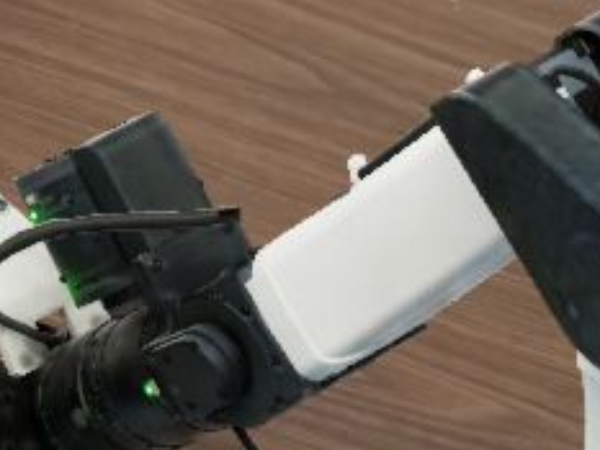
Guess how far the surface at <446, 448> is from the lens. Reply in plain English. About 2.54 m from the camera.
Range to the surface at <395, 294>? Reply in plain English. Approximately 2.16 m.
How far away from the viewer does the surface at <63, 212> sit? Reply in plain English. 2.29 m.
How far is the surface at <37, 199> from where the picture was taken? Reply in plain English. I'd say 2.30 m.
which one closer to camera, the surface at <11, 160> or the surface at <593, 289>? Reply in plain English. The surface at <593, 289> is nearer.
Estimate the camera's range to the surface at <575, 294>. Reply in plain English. About 2.04 m.
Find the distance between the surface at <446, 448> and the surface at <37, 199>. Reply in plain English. About 0.32 m apart.
